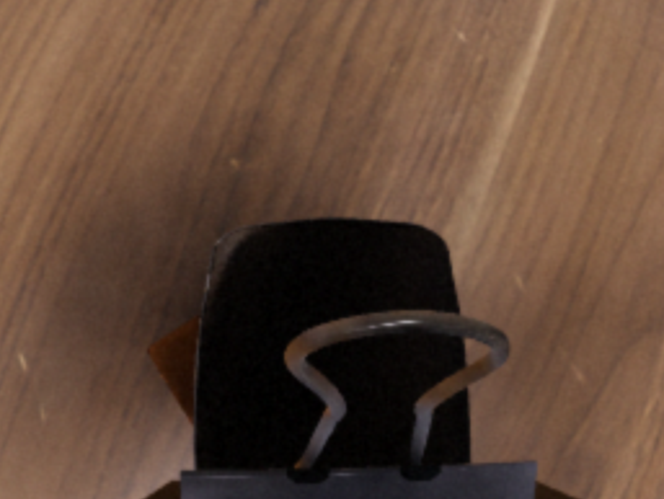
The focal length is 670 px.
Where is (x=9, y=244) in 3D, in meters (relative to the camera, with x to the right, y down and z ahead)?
(-0.106, -0.004, 0.203)

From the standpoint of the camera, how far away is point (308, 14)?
0.23 metres

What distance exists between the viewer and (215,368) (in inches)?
5.33

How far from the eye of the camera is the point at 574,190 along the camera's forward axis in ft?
0.73

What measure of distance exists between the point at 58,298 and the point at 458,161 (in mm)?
138

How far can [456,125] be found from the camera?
0.22 meters

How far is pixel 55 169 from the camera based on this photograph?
0.688 ft

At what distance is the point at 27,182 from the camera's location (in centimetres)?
20.8

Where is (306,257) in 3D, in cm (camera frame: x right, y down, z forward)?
(-0.5, 0.2, 14.1)

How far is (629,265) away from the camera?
220 millimetres

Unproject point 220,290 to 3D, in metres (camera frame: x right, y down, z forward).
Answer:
(-0.023, 0.009, 0.139)

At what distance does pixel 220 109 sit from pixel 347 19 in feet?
0.18

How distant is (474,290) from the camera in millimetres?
213

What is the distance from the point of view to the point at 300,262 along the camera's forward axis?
141 mm
